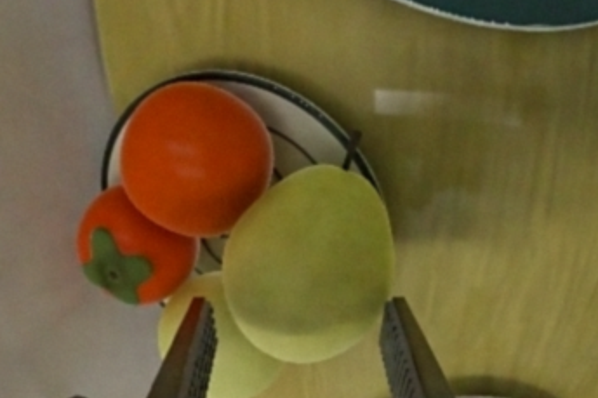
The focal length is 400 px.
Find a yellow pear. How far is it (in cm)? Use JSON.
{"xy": [313, 242], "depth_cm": 14.1}
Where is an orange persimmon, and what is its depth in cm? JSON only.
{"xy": [183, 185], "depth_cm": 15.4}
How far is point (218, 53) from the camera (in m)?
0.182
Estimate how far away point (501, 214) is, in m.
0.177
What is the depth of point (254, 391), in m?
0.206
